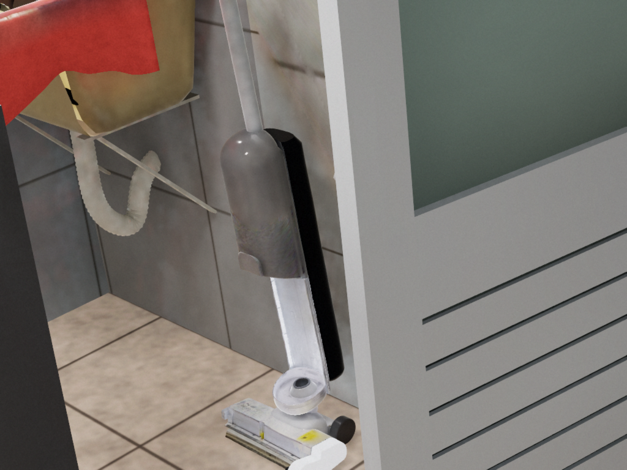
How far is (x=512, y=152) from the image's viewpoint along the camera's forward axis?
4.028ft

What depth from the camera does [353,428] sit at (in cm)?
254.5

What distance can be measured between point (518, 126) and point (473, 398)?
0.887 feet

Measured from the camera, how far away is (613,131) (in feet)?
4.261

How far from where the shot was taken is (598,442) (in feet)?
4.691

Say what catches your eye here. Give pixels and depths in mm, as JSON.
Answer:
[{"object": "cordless cleaner", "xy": [283, 226], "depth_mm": 2314}]

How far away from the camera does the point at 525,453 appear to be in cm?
136.5

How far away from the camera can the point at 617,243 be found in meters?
1.346

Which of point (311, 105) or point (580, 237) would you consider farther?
point (311, 105)

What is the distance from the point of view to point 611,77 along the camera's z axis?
127.4cm

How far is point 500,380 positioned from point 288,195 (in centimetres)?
105.1

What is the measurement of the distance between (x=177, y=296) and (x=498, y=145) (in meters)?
1.856

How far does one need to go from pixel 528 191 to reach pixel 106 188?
1.920 metres

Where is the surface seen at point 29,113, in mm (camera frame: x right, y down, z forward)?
(-547, -234, 2562)

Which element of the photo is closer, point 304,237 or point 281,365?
point 304,237

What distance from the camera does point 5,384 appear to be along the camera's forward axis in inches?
73.71

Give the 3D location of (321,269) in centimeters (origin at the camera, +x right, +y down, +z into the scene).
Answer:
(1.5, 6.3, 241.8)

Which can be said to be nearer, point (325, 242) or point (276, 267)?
point (276, 267)
